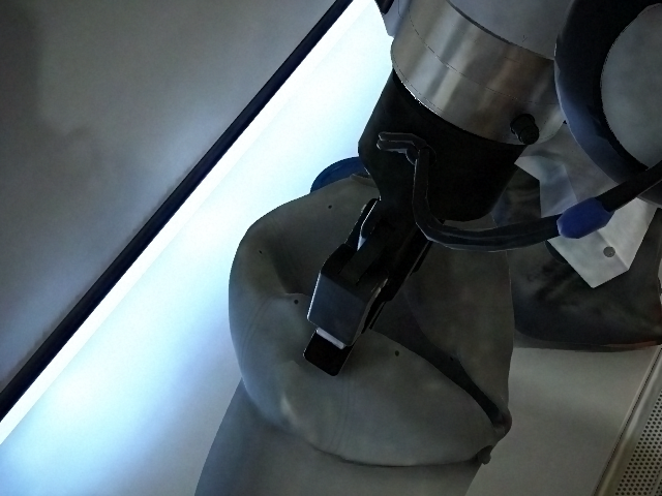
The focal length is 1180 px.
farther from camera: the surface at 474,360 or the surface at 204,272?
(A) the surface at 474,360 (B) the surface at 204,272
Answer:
B
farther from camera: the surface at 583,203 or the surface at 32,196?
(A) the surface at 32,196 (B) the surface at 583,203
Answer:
A
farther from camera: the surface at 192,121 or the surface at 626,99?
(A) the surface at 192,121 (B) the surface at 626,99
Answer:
A
